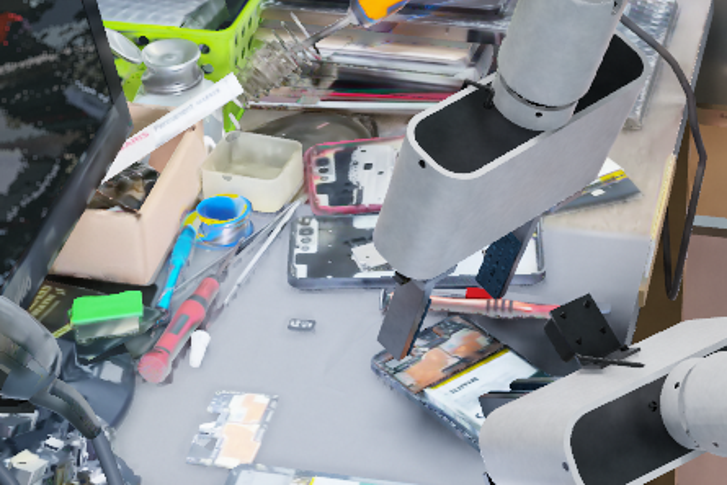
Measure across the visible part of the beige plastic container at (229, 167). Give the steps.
Real size ≈ 6.3 cm
Edge pixels: (204, 161), (300, 180)
Apparent size = √((300 − 204)² + (180 − 161)²) = 98 px
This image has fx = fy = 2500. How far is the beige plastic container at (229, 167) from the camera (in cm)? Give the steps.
Distance = focal length × real size / apparent size = 2500 × 6.3 / 98 = 160.7 cm
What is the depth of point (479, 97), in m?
1.318
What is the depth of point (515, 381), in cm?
141.8
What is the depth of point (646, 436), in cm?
123.7
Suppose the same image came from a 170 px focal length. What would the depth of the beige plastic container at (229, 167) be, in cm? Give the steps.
Distance = focal length × real size / apparent size = 170 × 6.3 / 98 = 10.9 cm
